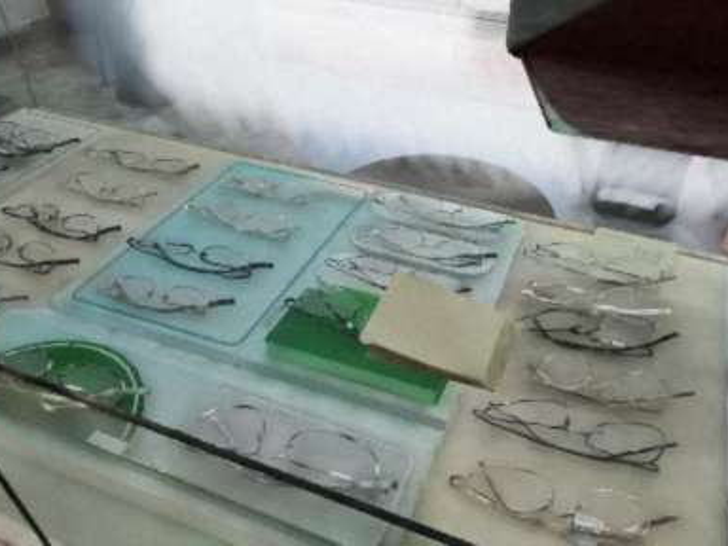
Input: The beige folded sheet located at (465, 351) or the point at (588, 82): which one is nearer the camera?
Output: The beige folded sheet located at (465, 351) is closer.
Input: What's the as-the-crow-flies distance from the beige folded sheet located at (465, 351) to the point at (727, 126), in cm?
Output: Around 27.6 cm, point to point.
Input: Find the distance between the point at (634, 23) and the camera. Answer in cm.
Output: That's 42.7 cm.
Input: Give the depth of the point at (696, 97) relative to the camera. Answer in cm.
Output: About 41.9 cm from the camera.
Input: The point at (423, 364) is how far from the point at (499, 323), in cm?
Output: I get 3.6 cm.
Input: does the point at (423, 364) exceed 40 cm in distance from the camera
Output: no
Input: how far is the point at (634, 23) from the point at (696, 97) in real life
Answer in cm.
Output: Just about 6.9 cm.
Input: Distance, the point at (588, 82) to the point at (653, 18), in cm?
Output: I get 5.8 cm.
